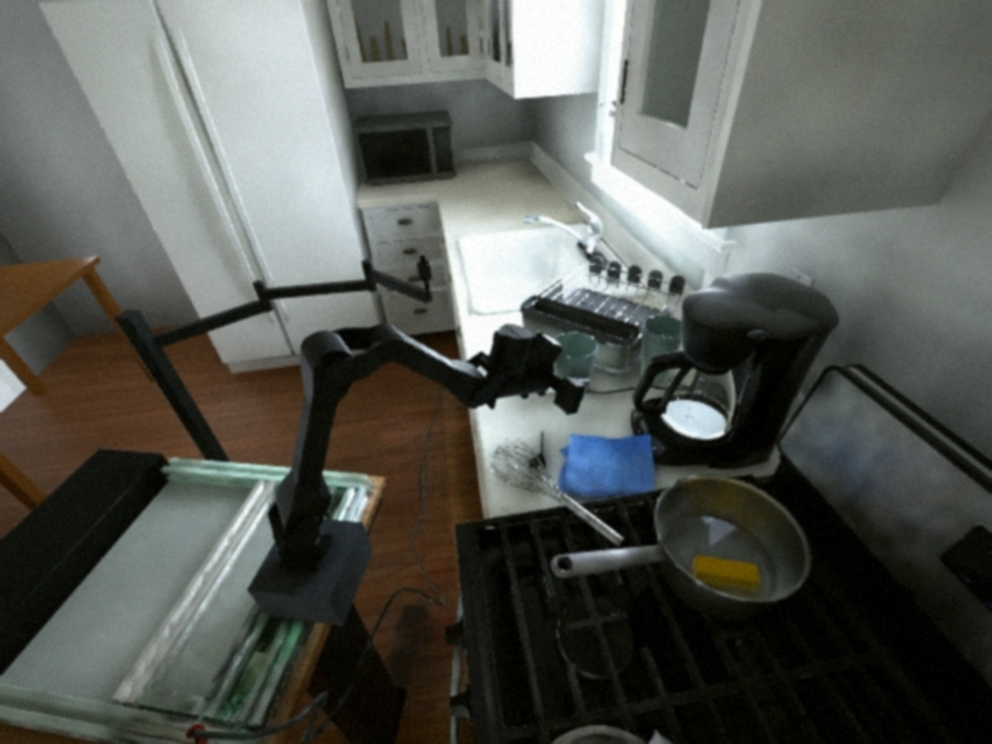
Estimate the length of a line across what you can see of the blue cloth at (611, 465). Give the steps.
True size ≈ 17.1 cm
Edges: (563, 465), (653, 465)
Size in pixels = 653 − 563 = 90 px
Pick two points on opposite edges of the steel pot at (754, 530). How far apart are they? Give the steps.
True size ≈ 17.4 cm
Edges: (674, 591), (704, 474)
Size in pixels = √((704 − 674)² + (591 − 474)²) = 121 px
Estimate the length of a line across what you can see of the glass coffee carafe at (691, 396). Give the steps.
True size ≈ 18.4 cm
Edges: (641, 376), (733, 413)
Size in pixels = √((733 − 641)² + (413 − 376)²) = 99 px
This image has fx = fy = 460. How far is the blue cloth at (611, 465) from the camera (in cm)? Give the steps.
Depth = focal length × true size ÷ size in pixels = 460 × 17.1 ÷ 90 = 87.4 cm
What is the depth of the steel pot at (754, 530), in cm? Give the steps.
Depth = focal length × true size ÷ size in pixels = 460 × 17.4 ÷ 121 = 66.1 cm
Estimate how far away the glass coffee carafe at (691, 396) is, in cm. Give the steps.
Depth = focal length × true size ÷ size in pixels = 460 × 18.4 ÷ 99 = 85.5 cm
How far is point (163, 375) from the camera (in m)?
0.932
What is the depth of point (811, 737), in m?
0.522
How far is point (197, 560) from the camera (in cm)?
91.7
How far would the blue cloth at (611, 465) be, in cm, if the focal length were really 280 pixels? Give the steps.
Depth = focal length × true size ÷ size in pixels = 280 × 17.1 ÷ 90 = 53.2 cm
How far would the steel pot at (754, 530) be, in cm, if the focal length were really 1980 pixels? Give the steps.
Depth = focal length × true size ÷ size in pixels = 1980 × 17.4 ÷ 121 = 284.7 cm
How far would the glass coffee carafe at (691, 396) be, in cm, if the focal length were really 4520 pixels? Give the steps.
Depth = focal length × true size ÷ size in pixels = 4520 × 18.4 ÷ 99 = 840.1 cm
